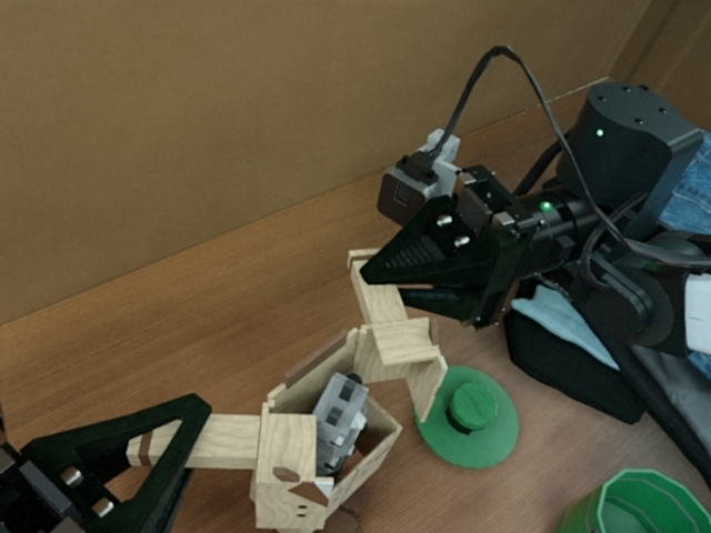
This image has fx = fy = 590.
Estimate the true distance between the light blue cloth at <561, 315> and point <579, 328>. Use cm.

2

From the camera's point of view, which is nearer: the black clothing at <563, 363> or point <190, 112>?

point <190, 112>

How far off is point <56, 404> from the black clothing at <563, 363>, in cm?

44

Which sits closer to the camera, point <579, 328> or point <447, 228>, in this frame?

point <447, 228>

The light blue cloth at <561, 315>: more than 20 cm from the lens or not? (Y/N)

Y

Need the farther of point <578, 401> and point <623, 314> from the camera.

point <578, 401>

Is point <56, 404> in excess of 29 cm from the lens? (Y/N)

Y

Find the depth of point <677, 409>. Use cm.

53

